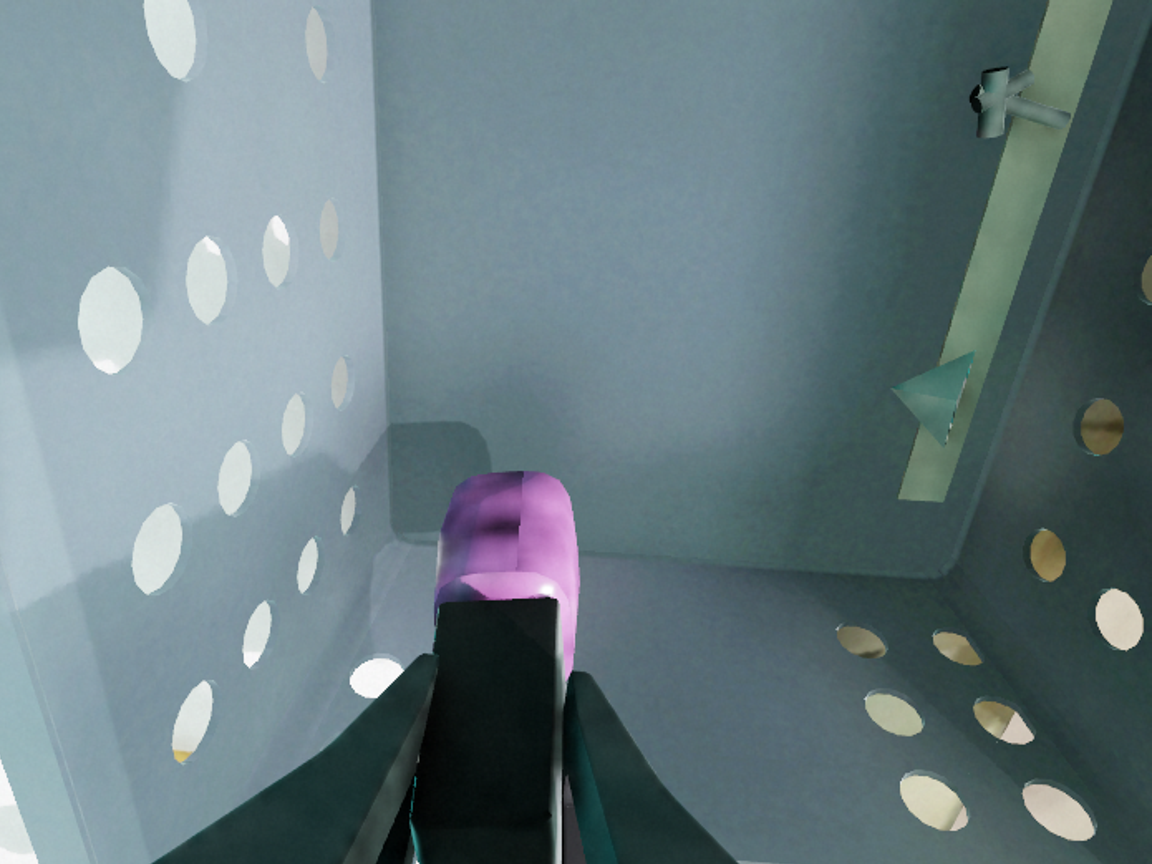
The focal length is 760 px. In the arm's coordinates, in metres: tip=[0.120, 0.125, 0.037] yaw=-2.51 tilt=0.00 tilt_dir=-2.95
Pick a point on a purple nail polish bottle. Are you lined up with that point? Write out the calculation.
Purple nail polish bottle: pixel (513, 536)
Going straight down, the gripper lands at: (506, 647)
Offset right in the picture ≈ -0.001 m
Offset up in the picture ≈ 0.013 m
Picture right, in the arm's axes = (cos(yaw), sin(yaw)) = (cos(-2.51), sin(-2.51)) = (-0.807, -0.590)
Picture up, in the arm's axes = (-sin(yaw), cos(yaw)) = (0.590, -0.807)
Move = offset right × picture right + offset up × picture up = -0.001 × (-0.807, -0.590) + 0.013 × (0.590, -0.807) = (0.008, -0.010) m
Goal = tip + move = (0.120, 0.125) + (0.008, -0.010) = (0.128, 0.115) m
Length of the move = √(0.008² + (-0.010)²) = 0.013 m
Lined up (within 0.02 m)? 0.013 < 0.02, so yes
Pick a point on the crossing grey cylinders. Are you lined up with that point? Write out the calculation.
Crossing grey cylinders: pixel (998, 100)
Going straight down, the gripper lands at: (506, 647)
Offset right in the picture ≈ 0.080 m
Offset up in the picture ≈ 0.088 m
Picture right, in the arm's axes = (cos(yaw), sin(yaw)) = (cos(-2.51), sin(-2.51)) = (-0.807, -0.590)
Picture up, in the arm's axes = (-sin(yaw), cos(yaw)) = (0.590, -0.807)
Move = offset right × picture right + offset up × picture up = 0.080 × (-0.807, -0.590) + 0.088 × (0.590, -0.807) = (-0.013, -0.118) m
Goal = tip + move = (0.120, 0.125) + (-0.013, -0.118) = (0.107, 0.007) m
Length of the move = √((-0.013)² + (-0.118)²) = 0.119 m
Lined up (within 0.02 m)? 0.119 ≥ 0.02, so no
